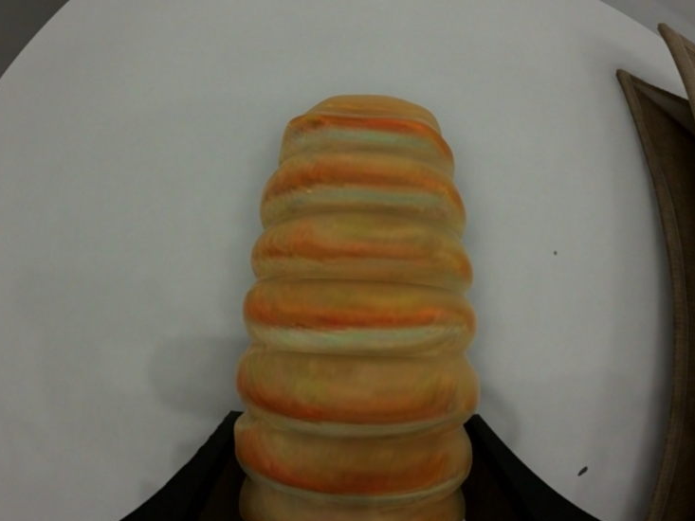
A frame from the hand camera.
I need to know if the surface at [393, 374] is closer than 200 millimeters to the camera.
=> Yes
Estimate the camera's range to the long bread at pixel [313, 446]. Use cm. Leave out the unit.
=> 6.4
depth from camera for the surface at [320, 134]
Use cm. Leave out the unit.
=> 9.0
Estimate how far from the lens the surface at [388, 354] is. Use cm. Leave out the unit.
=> 7.1
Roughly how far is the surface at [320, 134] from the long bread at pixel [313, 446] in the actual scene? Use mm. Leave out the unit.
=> 80
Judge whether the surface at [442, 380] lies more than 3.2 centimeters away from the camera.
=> Yes
